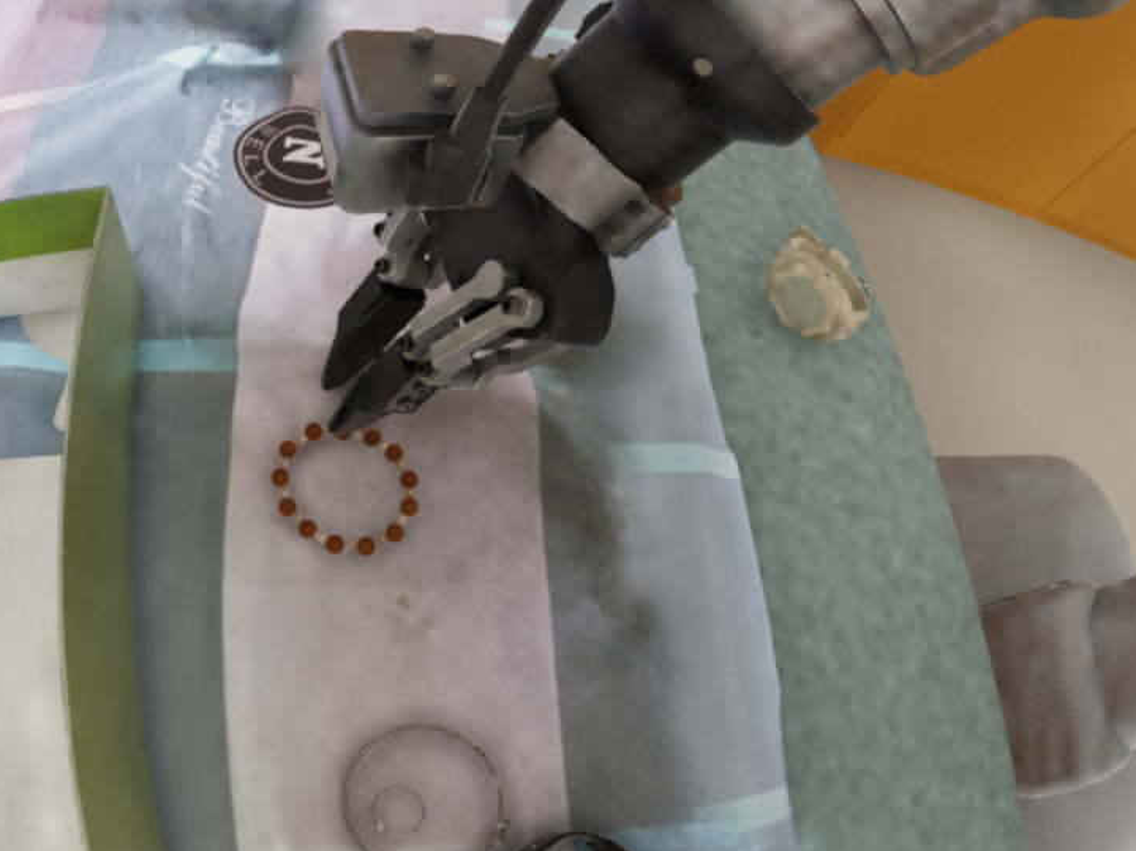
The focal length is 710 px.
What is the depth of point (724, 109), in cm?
14.6
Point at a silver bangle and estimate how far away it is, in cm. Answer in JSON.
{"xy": [498, 831], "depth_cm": 23.7}
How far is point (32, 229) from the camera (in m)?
0.190
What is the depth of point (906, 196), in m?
1.371
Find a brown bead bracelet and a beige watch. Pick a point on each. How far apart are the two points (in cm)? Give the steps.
Brown bead bracelet: pixel (408, 504), depth: about 26.6 cm
Beige watch: pixel (835, 299), depth: about 36.3 cm
Difference in the image plane: about 22.3 cm
Depth difference = 36.3 - 26.6 = 9.7 cm
Distance = sqrt(difference in the image plane^2 + depth difference^2) = sqrt(22.3^2 + 9.7^2) = 24.3 cm
